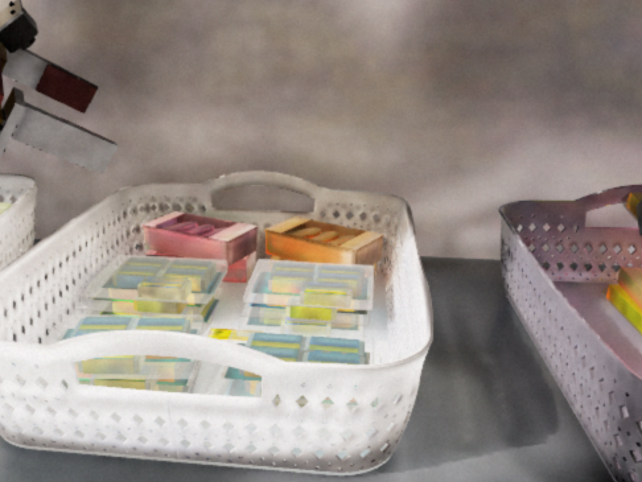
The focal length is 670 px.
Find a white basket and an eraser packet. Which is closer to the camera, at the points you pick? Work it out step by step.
White basket: at (4, 377), depth ≈ 34.2 cm
Eraser packet: at (297, 287), depth ≈ 48.8 cm
Depths: 34.2 < 48.8
Answer: white basket
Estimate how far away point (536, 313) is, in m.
0.451
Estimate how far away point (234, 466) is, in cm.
35.8
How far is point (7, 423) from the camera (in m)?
0.360
